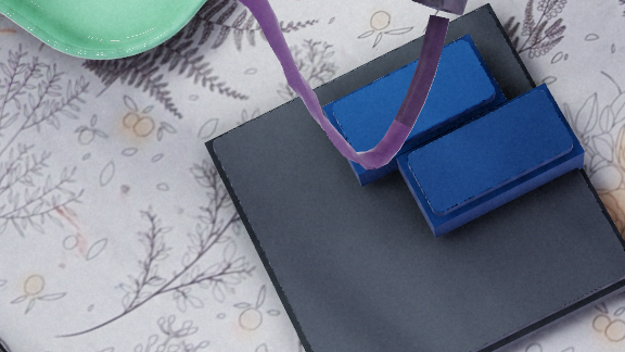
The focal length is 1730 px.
The photo places the dark base plate at (345, 258) at a depth of 67.0 cm.
The photo places the blue toy brick at (545, 147) at a depth of 65.3 cm.
The true length of the blue toy brick at (545, 147), not its pixel size, is 6.5 cm.
The breadth of the blue toy brick at (545, 147) is about 3.5 cm.
The dark base plate at (345, 258) lies at a distance from the blue toy brick at (545, 147) of about 8.7 cm.
